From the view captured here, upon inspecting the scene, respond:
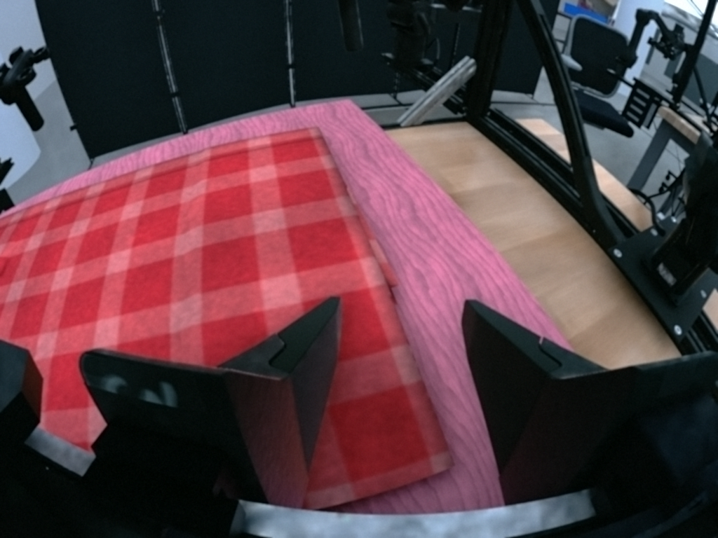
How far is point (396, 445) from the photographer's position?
96 millimetres

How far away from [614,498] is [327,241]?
0.132 metres

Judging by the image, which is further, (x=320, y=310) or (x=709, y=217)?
(x=709, y=217)

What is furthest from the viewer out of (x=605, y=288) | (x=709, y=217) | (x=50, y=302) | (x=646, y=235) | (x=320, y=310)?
(x=646, y=235)

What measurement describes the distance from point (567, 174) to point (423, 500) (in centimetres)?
43.4

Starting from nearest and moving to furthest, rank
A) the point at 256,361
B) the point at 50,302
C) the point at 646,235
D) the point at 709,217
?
the point at 256,361 → the point at 50,302 → the point at 709,217 → the point at 646,235

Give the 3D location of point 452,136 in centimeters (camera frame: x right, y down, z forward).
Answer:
(13.1, -18.6, 43.4)

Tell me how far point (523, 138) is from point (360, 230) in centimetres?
41.9

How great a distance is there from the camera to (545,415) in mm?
56

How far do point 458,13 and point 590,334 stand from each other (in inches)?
26.10

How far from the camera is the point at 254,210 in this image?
154mm

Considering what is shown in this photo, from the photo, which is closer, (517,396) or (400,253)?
(517,396)

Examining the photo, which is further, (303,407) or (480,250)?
(480,250)

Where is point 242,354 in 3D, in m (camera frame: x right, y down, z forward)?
(-0.024, 0.018, 0.065)

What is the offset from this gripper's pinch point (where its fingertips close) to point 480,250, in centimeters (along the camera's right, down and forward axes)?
(4.7, -2.4, 5.1)

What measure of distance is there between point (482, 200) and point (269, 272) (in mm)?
284

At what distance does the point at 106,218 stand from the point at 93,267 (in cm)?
3.9

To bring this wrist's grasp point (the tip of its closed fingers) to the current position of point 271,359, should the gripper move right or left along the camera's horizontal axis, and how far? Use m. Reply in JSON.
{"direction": "left", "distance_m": 0.032}

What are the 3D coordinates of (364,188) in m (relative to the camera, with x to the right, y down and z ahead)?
(0.003, -0.046, 0.189)

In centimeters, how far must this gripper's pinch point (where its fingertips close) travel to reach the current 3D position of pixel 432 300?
3.6

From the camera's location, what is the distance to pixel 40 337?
0.351 feet

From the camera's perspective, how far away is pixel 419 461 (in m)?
0.093

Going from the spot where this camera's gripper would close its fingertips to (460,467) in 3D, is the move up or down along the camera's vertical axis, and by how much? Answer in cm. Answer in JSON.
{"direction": "down", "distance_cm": 5.4}

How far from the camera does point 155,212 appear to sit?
0.517 ft

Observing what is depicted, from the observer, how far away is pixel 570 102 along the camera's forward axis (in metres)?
0.289

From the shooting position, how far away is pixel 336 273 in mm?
133

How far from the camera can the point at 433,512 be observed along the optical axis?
0.089 metres
